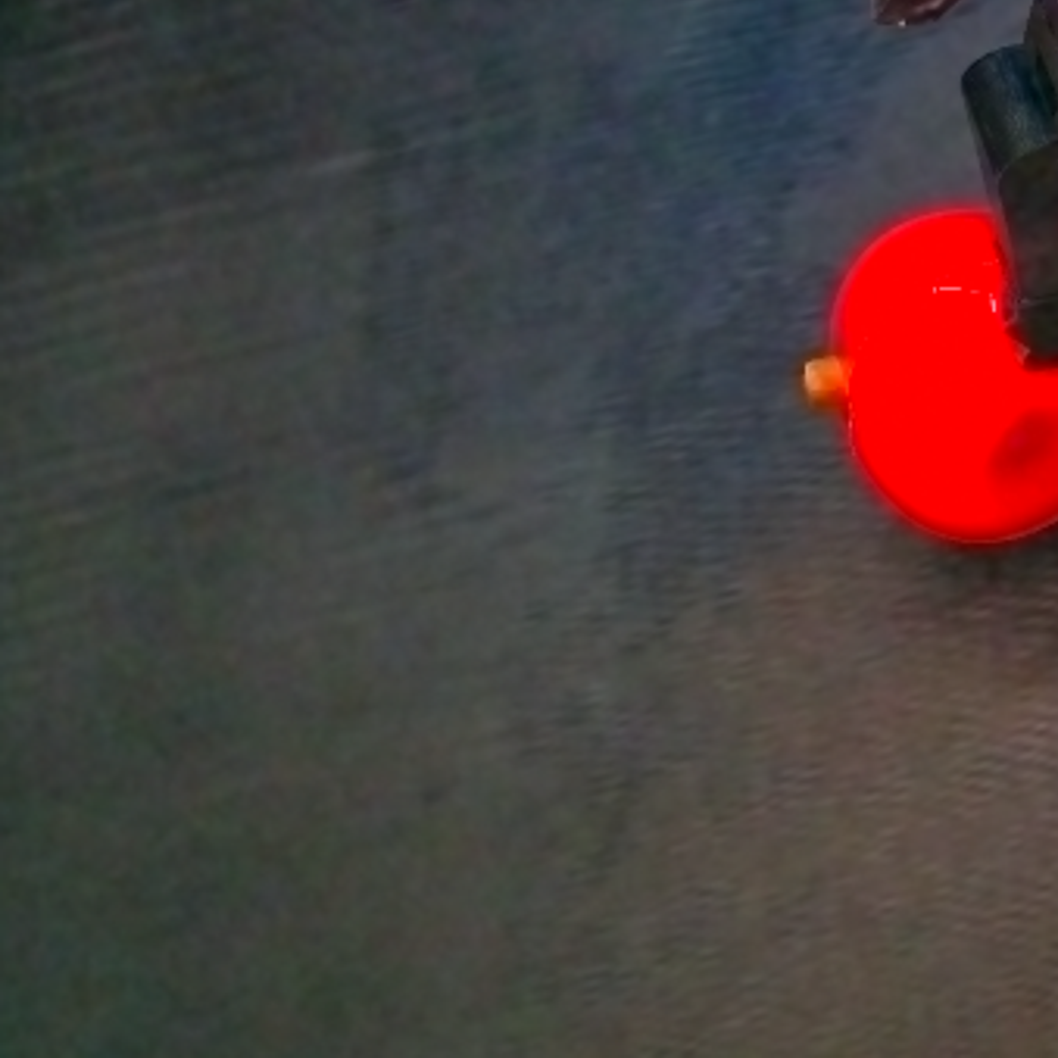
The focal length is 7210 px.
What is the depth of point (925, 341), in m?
1.102
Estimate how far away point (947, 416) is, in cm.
110.1
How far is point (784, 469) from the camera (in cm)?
116.5
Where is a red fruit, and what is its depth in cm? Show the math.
Pixel: (884, 276)
Endpoints: (808, 399), (970, 209)
Size in the image = √((970 - 808)² + (399 - 209)²) = 250 px
Real size ≈ 3.9 cm
Depth = focal length × real size / size in the image = 7210 × 3.9 / 250 = 112.5 cm
